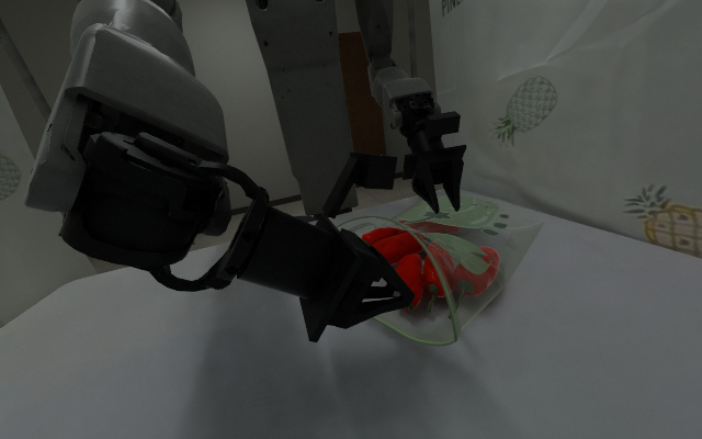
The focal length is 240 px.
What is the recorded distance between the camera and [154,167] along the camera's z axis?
123 millimetres

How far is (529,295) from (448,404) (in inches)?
6.92

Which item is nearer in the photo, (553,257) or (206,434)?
(206,434)

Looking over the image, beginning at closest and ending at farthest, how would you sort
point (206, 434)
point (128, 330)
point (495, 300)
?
point (206, 434), point (495, 300), point (128, 330)

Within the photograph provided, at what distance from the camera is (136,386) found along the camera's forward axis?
0.263m

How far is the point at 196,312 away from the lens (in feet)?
1.207

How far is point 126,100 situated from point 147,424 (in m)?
0.276

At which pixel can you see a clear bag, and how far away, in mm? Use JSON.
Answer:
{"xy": [505, 236], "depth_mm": 345}

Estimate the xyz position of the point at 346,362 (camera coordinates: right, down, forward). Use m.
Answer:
(-0.005, 0.147, 0.250)

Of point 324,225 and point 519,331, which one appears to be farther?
point 519,331

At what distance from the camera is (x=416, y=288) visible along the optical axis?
0.287m

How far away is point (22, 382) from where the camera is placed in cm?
29.4

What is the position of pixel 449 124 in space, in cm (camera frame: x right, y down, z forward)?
(14.1, -13.6, 34.9)

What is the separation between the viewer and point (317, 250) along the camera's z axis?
0.574 feet

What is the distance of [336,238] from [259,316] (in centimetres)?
22.1

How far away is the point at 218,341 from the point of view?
1.001 ft

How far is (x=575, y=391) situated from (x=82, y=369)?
52.1 centimetres

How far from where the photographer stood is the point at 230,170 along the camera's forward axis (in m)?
0.148
